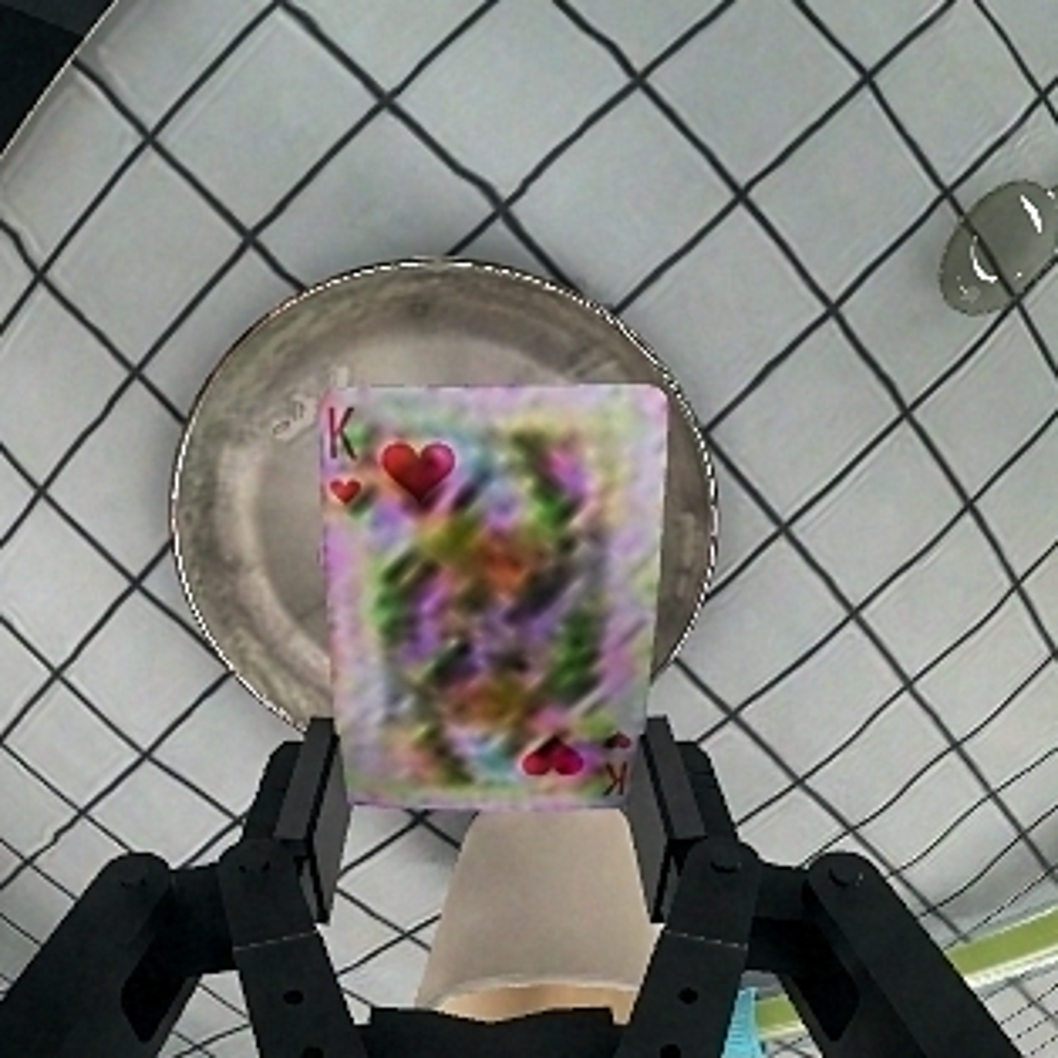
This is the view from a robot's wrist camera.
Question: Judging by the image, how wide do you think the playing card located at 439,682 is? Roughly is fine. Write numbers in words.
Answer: Six centimetres.

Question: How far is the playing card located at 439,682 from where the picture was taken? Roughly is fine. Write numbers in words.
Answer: Fourteen centimetres.

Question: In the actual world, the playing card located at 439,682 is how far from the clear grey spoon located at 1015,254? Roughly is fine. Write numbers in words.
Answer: Nineteen centimetres.

